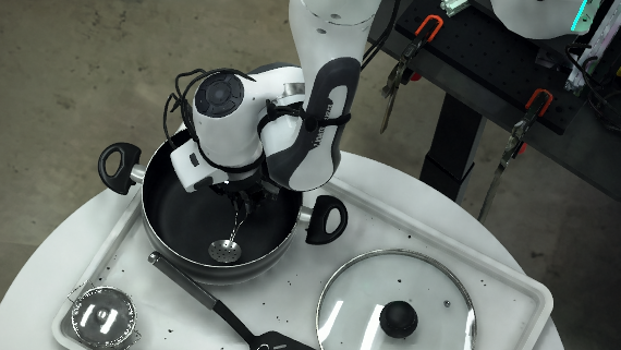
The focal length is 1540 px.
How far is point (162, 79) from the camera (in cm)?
331.1
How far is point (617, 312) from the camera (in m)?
3.172
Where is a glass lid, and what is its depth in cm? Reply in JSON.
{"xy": [422, 315], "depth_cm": 233.9}
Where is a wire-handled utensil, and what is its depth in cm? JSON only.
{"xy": [230, 256], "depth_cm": 236.0}
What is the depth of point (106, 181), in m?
2.313
